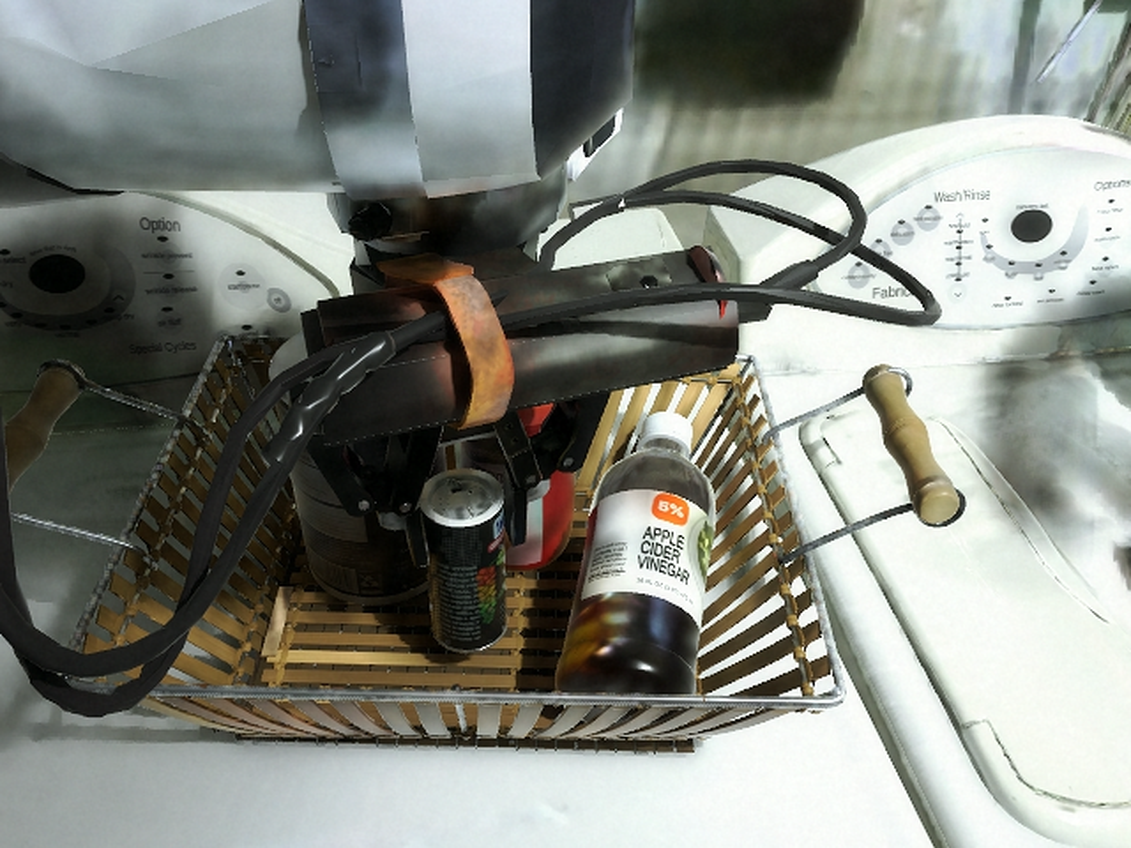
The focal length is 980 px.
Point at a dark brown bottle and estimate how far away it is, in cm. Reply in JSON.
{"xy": [644, 537], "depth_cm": 50.0}
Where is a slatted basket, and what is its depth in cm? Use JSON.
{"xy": [534, 707], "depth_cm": 41.7}
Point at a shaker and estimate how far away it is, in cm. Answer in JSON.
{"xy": [476, 509], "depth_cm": 45.5}
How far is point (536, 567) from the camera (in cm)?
56.8
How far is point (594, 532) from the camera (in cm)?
52.0
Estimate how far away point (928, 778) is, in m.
0.488
